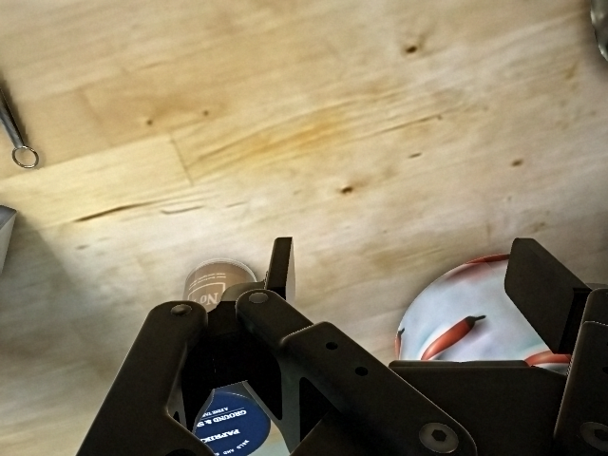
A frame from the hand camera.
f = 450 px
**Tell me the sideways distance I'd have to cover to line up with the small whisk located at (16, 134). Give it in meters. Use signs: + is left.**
0.178

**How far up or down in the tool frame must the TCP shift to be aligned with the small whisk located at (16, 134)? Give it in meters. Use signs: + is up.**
0.029

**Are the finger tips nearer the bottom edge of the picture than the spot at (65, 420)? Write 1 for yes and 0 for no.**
0

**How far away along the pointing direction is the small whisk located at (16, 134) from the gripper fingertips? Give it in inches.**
2.7

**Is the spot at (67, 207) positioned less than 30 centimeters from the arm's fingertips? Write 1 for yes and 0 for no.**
1

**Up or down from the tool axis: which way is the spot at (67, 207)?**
down

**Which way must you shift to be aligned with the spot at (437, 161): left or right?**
right

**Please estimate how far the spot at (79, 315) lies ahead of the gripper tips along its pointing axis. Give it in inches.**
3.5

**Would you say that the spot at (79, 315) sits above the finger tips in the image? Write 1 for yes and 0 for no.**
0

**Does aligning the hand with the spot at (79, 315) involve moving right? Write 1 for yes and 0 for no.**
0

